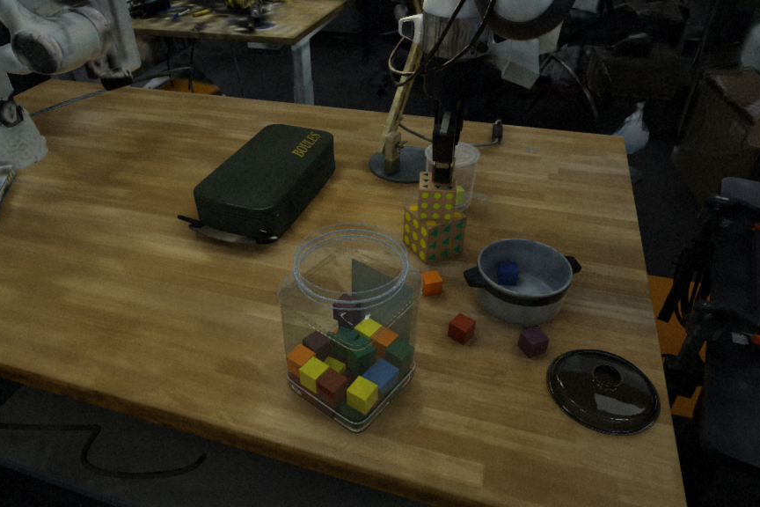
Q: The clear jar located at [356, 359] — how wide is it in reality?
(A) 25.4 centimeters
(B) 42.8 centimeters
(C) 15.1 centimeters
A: C
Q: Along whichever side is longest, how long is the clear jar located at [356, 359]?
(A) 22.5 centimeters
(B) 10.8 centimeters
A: A
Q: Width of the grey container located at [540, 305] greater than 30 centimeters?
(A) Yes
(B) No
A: B
